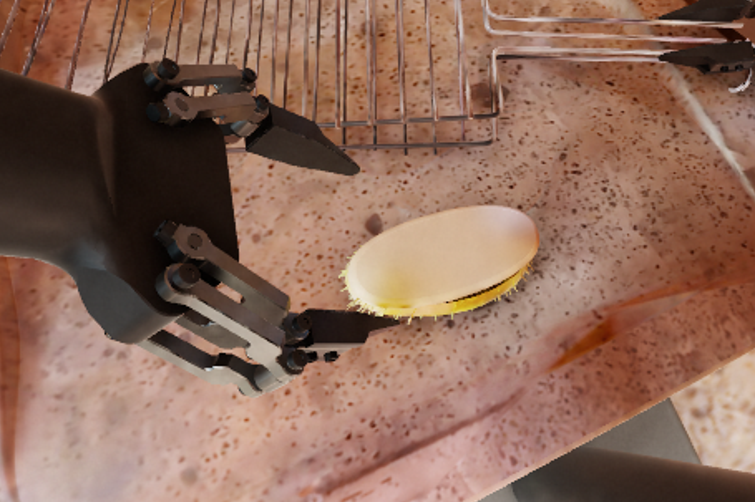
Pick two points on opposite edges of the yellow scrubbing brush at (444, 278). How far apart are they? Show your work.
Physical size ≈ 5.9 cm
Edge pixels: (428, 215), (453, 313)
Size in the image = √((453 - 428)² + (313 - 215)²) = 101 px
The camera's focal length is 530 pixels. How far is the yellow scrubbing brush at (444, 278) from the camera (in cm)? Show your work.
Depth = focal length · physical size / size in the image = 530 · 5.9 / 101 = 31.0 cm
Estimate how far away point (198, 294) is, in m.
0.149
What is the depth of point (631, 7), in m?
0.416
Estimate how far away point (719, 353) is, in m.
0.324
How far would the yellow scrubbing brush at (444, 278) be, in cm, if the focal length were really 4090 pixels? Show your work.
Depth = focal length · physical size / size in the image = 4090 · 5.9 / 101 = 238.9 cm
